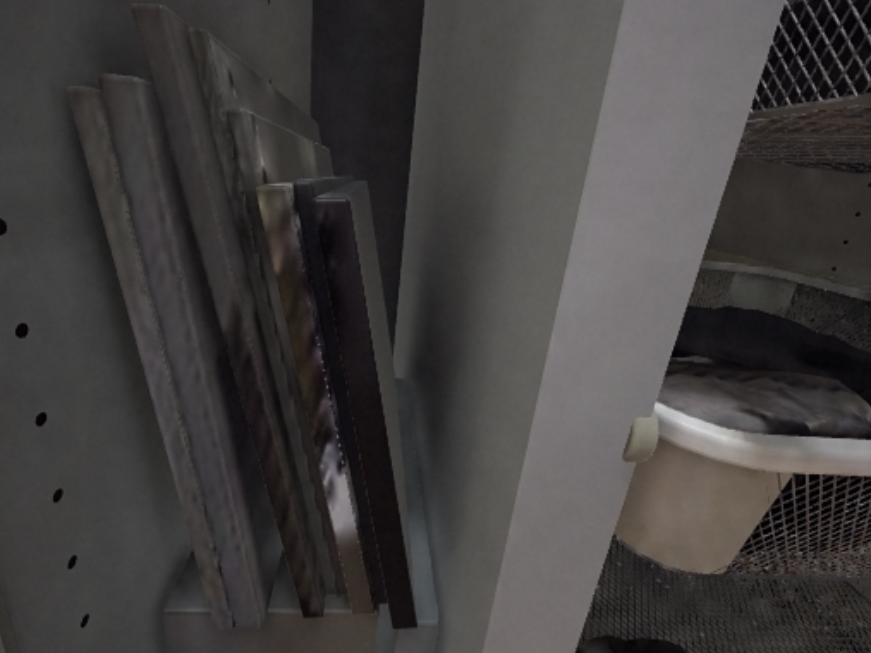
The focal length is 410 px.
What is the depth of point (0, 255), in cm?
11.9
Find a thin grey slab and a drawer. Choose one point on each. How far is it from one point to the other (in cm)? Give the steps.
Thin grey slab: at (193, 153), depth ≈ 15.2 cm
Drawer: at (677, 488), depth ≈ 16.2 cm
Difference across the image ≈ 22.5 cm
Depth difference = 16.2 − 15.2 = 1.0 cm
Distance = √(difference across the image² + depth difference²) = √(22.5² + 1.0²) = 22.5 cm
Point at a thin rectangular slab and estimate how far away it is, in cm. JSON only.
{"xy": [227, 76], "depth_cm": 17.0}
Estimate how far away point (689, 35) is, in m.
0.097
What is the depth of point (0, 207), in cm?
11.8
